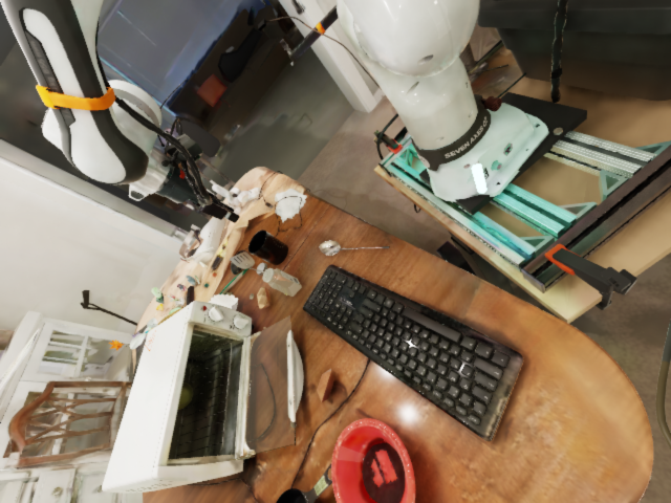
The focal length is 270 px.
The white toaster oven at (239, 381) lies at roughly 695 mm from the camera.
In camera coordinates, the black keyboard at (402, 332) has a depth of 515 mm.
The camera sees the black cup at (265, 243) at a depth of 809 mm.
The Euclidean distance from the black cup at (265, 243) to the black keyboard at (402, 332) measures 479 mm.
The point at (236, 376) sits 728 mm from the camera.
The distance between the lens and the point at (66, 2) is 275 mm.
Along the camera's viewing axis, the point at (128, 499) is 1533 mm out.
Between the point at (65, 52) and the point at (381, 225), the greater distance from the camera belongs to the point at (381, 225).
